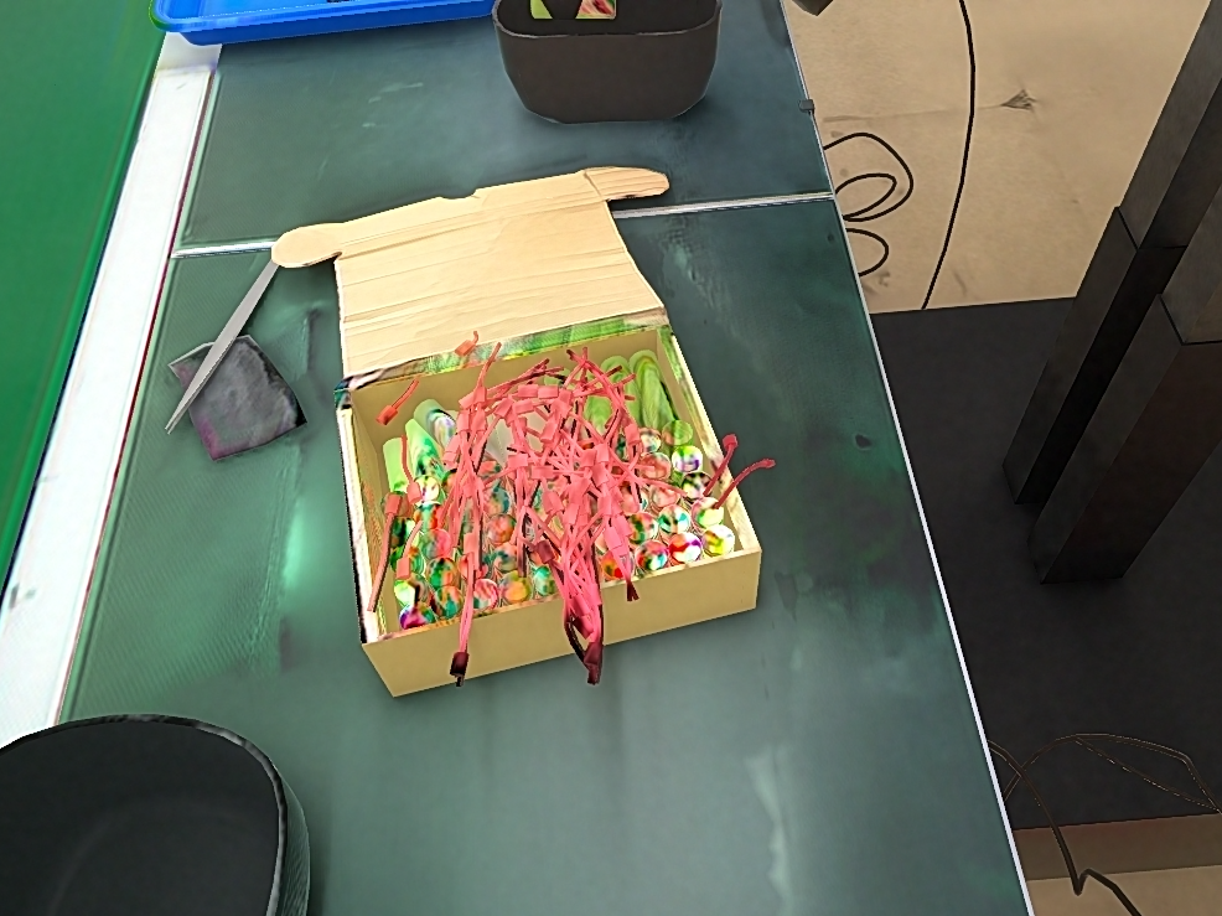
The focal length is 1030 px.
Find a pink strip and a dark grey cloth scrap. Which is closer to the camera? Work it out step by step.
Pink strip: at (614, 526), depth ~ 41.3 cm
Dark grey cloth scrap: at (263, 410), depth ~ 53.9 cm
Comparison: 41.3 < 53.9
Closer: pink strip
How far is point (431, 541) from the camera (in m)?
0.44
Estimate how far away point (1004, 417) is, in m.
1.13
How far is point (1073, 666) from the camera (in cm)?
96.7
